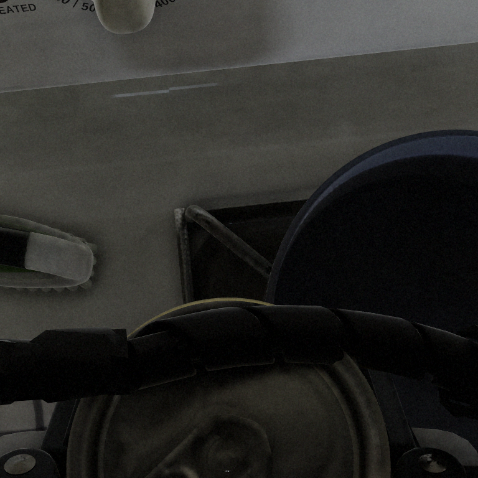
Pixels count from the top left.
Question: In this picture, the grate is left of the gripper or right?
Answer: Horizontally, the grate is offset from the gripper to the left.

